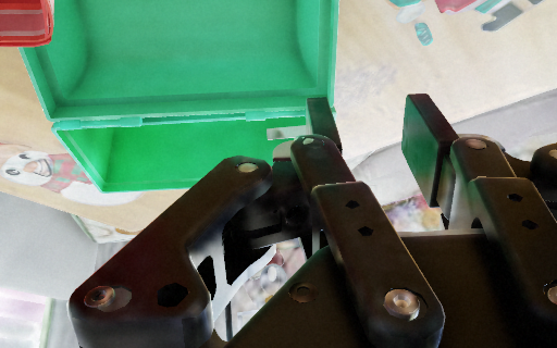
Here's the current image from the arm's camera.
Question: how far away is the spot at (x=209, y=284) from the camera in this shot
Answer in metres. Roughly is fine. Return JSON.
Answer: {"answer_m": 0.11}

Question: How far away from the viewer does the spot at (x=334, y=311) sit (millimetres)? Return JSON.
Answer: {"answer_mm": 84}

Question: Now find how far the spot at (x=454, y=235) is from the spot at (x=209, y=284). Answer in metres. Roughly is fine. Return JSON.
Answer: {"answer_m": 0.05}

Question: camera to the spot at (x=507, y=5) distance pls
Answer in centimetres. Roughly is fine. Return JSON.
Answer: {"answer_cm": 27}

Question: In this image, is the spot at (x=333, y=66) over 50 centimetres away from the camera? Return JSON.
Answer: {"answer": false}

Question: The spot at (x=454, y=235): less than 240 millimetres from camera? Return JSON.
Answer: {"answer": true}

